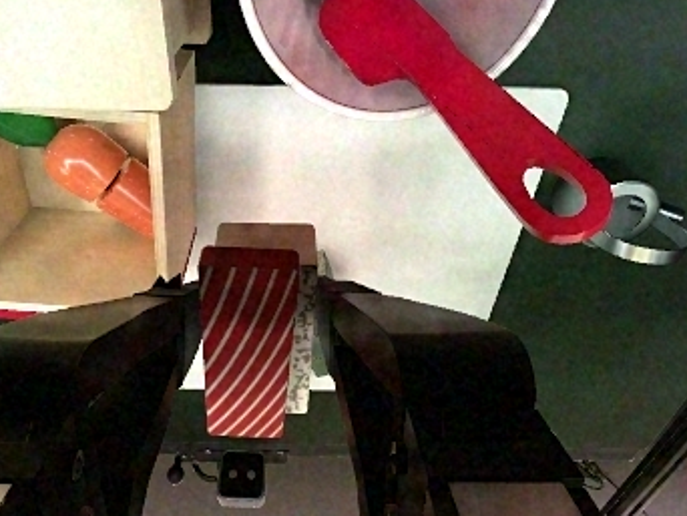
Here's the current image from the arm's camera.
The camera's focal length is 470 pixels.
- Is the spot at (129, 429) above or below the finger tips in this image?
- The spot at (129, 429) appears below the finger tips in the image.
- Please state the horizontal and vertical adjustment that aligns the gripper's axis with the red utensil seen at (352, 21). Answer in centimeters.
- Move 3.5 cm to the right and 8.1 cm up.
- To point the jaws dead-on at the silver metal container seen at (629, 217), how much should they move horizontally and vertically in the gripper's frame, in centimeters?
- In the tool frame, pointing the fingers straight at the silver metal container seen at (629, 217) calls for a shift of 22.9 cm to the right and 3.1 cm down.
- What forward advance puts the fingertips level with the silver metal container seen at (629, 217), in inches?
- Close to 5.7 in.
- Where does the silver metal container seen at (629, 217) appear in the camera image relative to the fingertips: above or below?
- In the camera image, the silver metal container seen at (629, 217) is above the fingertips.
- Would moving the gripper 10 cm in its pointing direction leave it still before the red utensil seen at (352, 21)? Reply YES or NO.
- NO
